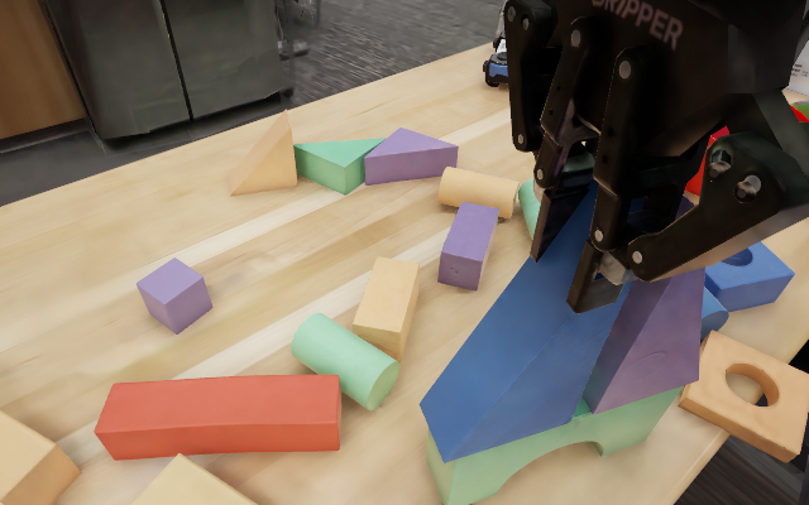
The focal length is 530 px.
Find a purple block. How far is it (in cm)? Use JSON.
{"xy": [167, 284], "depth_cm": 41.7}
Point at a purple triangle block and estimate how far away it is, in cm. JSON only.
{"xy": [395, 160], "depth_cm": 56.9}
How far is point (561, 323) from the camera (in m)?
0.218
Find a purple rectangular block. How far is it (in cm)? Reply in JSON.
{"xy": [470, 219], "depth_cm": 48.5}
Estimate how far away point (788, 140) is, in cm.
12.5
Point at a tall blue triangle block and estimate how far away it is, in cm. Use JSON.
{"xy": [467, 412], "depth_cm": 26.0}
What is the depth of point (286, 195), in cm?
56.7
